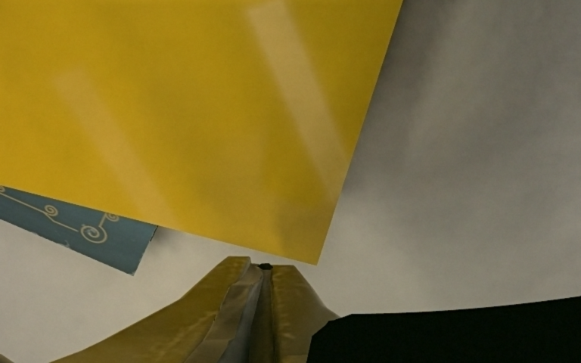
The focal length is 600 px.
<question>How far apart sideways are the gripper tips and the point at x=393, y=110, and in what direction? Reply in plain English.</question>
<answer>Best guess: 1 inch to the right.</answer>
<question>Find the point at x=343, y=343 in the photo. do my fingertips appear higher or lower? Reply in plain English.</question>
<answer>In the photo, the fingertips appear higher than the point at x=343, y=343.</answer>
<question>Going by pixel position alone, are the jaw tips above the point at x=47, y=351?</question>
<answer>Yes.</answer>
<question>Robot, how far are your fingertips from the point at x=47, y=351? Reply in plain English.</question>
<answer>My estimate: 6 inches.</answer>
